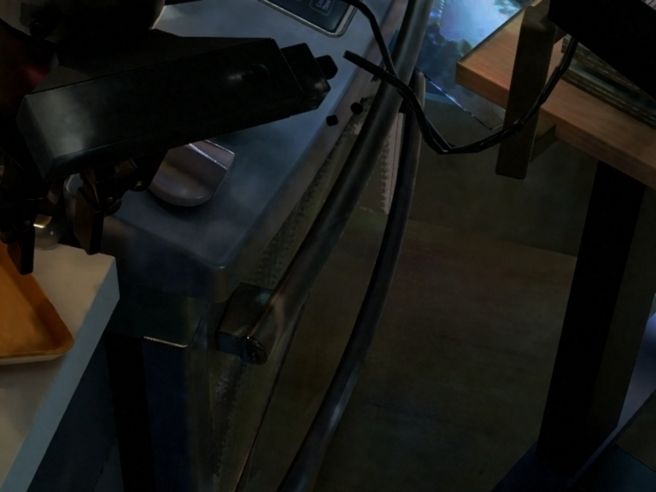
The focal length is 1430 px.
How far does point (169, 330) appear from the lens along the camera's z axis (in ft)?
3.070

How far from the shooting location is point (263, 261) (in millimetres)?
1128

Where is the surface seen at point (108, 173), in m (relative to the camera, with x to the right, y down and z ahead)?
(-0.118, -0.039, 0.774)

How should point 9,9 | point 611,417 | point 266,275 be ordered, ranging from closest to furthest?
point 9,9
point 266,275
point 611,417

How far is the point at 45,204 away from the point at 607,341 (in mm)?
792

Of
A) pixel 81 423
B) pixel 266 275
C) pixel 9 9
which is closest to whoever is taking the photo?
pixel 9 9

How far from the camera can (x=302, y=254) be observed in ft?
3.462

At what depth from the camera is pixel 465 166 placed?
73.82 inches

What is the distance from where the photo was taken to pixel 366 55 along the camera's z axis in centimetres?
102.4

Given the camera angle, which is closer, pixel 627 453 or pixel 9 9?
pixel 9 9

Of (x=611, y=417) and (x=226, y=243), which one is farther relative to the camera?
(x=611, y=417)

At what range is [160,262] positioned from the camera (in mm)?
881

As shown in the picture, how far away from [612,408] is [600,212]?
0.370 m

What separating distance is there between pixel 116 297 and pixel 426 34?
3.292 feet

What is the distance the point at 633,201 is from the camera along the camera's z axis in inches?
52.61

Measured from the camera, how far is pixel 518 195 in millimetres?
1888

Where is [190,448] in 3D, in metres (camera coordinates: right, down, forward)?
(-0.099, 0.145, 1.032)

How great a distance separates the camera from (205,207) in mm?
892

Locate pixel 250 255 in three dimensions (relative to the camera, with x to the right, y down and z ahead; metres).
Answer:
(-0.049, 0.006, 0.911)

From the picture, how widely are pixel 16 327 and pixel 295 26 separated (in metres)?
0.314

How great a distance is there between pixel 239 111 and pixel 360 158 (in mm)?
463

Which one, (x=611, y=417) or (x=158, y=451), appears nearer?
(x=158, y=451)

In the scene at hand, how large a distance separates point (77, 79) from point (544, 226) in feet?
4.393
